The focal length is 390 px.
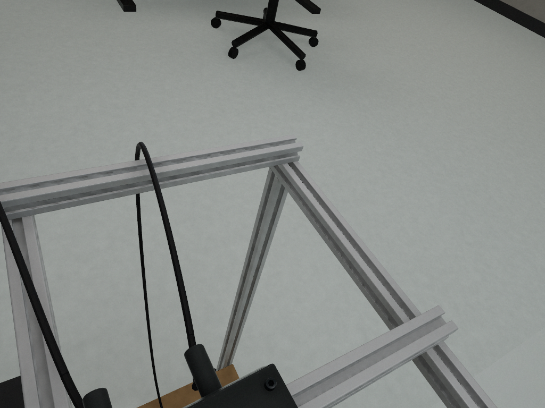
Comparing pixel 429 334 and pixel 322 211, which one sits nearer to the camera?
pixel 429 334

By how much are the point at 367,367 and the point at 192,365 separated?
13.1 centimetres

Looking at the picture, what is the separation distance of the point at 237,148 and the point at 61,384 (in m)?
0.23

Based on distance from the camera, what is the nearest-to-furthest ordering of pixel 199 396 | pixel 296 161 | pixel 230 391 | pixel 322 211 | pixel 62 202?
1. pixel 230 391
2. pixel 62 202
3. pixel 322 211
4. pixel 296 161
5. pixel 199 396

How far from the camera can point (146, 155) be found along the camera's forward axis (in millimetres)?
297

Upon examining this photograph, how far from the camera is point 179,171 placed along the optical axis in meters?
0.33

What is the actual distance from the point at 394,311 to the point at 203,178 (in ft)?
0.64

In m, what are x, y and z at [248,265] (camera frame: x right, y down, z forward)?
(-0.034, 0.086, 0.539)

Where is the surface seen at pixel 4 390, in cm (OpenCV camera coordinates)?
(-27.4, 19.1, 39.6)

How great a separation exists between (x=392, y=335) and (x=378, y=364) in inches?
0.97

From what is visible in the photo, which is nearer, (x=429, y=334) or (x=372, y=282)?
(x=429, y=334)

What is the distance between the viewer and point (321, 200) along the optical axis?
371mm

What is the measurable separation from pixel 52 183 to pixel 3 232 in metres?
0.05

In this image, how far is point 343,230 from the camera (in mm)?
350

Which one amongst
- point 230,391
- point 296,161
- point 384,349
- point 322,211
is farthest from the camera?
point 296,161

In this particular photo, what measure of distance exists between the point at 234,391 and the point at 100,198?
0.22 meters

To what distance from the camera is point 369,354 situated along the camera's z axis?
24.4cm

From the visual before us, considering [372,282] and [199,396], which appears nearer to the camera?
[372,282]

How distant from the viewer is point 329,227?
1.127 feet

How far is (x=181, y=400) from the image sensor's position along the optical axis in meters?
0.70

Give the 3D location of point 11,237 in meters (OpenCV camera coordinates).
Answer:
(-0.151, 0.019, 0.223)

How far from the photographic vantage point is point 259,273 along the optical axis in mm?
540

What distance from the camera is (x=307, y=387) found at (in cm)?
22.2
